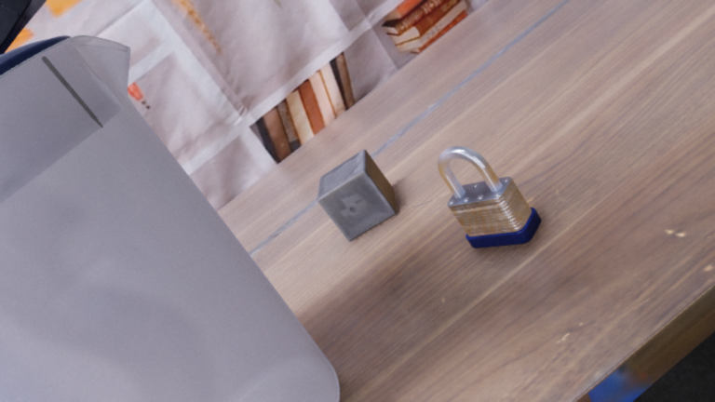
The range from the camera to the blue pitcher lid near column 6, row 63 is 27.1 cm.
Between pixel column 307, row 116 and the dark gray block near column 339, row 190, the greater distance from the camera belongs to pixel column 307, row 116.
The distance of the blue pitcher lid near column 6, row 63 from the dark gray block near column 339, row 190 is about 32.2 cm.
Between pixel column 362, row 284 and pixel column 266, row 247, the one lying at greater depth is pixel column 266, row 247.
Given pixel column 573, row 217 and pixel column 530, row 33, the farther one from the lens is pixel column 530, row 33.
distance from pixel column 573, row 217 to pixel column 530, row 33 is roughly 41.0 cm
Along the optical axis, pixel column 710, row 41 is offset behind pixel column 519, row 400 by 16.8 cm.
